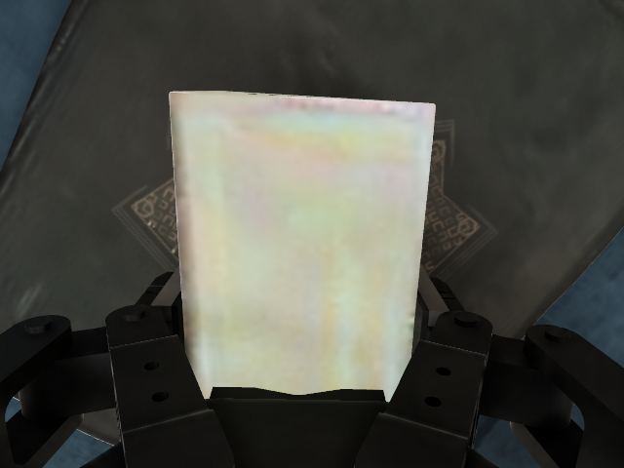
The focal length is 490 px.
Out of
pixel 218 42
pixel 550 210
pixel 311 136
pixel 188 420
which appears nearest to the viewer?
pixel 188 420

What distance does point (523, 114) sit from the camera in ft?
0.613

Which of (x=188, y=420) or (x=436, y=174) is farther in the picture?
(x=436, y=174)

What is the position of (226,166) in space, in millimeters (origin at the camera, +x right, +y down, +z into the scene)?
(-19, -15, 111)

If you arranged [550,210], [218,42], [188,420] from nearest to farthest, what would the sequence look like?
[188,420], [218,42], [550,210]

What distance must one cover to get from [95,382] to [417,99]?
144 millimetres

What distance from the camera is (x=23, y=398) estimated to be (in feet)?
0.336

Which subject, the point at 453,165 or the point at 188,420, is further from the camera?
the point at 453,165

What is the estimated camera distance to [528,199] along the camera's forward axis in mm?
197

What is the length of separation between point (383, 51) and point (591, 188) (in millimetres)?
101

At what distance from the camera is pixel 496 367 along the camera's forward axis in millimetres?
105

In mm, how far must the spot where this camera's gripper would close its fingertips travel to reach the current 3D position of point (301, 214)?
45

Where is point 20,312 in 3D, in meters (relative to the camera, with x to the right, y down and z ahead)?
(-0.126, 0.034, 0.210)

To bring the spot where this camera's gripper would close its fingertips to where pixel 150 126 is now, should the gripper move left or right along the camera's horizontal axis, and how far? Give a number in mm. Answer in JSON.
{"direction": "left", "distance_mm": 59}

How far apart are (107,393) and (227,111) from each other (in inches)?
2.64

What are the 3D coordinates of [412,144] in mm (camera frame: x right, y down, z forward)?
(23, -20, 109)

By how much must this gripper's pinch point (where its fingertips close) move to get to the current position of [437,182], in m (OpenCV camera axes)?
(0.053, -0.038, 0.041)

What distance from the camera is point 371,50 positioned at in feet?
0.588

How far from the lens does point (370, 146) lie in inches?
4.30

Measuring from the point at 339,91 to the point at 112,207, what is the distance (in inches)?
3.99

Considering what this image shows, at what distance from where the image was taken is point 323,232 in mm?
115

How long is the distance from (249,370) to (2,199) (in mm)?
137

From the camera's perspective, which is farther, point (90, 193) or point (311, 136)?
point (90, 193)

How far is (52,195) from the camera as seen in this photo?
19.5cm

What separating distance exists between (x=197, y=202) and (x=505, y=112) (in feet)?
0.429

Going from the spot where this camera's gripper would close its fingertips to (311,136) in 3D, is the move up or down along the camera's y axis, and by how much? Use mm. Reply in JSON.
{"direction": "up", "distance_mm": 39}

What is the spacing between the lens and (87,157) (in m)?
0.190
